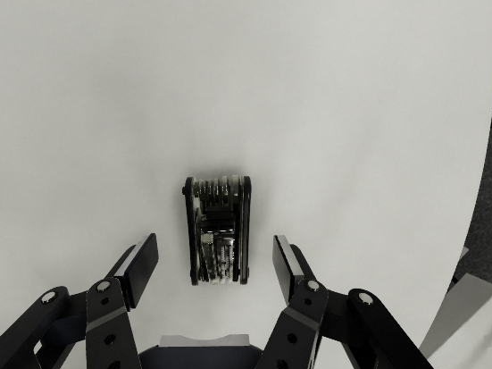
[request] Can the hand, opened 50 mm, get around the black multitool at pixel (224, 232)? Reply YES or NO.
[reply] YES
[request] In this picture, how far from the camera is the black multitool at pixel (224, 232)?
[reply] 127 mm
